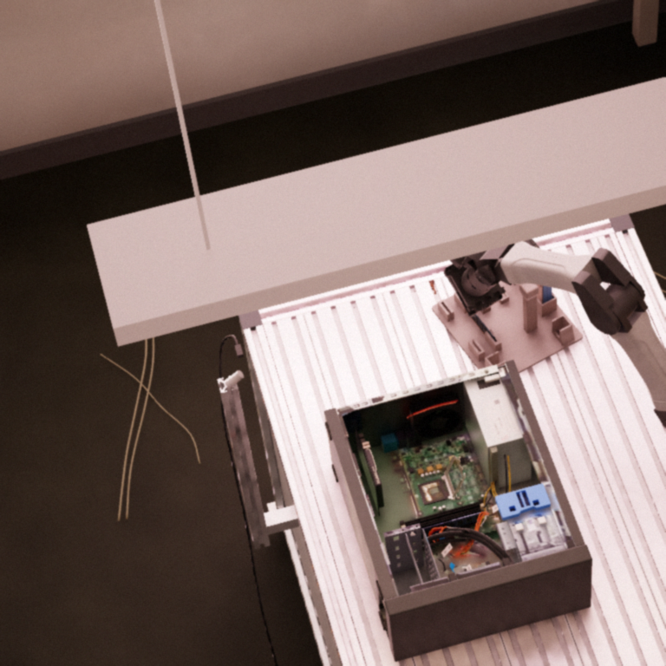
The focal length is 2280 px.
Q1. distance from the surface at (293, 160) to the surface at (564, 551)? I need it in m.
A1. They're about 2.03 m apart.

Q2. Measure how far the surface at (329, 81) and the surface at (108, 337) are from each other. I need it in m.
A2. 0.90 m

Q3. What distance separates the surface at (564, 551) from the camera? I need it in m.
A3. The depth is 3.91 m.

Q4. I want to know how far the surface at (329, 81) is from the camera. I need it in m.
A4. Around 5.77 m.

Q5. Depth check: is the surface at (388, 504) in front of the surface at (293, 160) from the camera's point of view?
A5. yes

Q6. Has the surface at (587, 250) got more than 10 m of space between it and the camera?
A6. no

